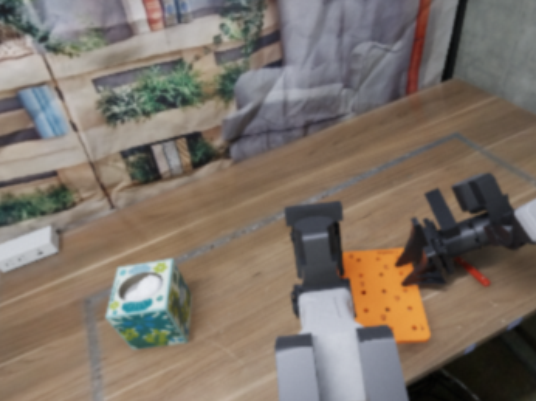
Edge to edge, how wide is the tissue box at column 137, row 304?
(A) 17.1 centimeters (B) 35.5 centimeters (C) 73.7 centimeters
(A)

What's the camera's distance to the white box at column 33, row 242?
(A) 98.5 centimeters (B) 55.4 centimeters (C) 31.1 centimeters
(A)

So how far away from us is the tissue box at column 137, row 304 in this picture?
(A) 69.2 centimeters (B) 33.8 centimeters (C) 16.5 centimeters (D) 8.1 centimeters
(A)

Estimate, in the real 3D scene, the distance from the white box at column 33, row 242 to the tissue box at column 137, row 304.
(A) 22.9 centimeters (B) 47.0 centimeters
(B)

